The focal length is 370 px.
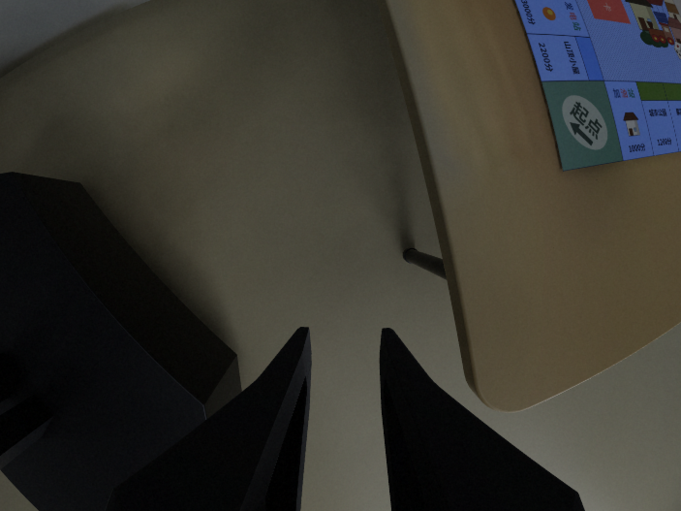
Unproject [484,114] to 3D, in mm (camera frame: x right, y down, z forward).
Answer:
(81, -79, 185)

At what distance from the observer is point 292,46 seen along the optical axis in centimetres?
66.1

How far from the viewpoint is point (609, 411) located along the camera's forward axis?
77.5cm

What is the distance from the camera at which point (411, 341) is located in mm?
726

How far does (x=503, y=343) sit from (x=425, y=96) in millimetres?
149

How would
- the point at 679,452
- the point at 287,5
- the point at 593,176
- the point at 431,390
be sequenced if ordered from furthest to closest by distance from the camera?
1. the point at 679,452
2. the point at 287,5
3. the point at 593,176
4. the point at 431,390

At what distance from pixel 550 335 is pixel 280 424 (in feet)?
0.640

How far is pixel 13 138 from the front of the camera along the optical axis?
649 mm

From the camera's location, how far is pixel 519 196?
19.0 cm

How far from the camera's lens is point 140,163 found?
0.672 metres

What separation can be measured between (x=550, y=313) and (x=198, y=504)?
0.709 feet

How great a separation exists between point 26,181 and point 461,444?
2.252ft

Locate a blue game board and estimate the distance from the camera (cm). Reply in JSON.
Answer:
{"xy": [603, 27], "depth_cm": 17.9}

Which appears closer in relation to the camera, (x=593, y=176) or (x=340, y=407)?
(x=593, y=176)

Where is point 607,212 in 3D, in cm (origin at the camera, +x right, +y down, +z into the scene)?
(17.4, -2.4, 19.3)

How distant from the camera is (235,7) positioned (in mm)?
646

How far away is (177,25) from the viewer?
645 mm

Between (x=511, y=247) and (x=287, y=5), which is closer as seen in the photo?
(x=511, y=247)
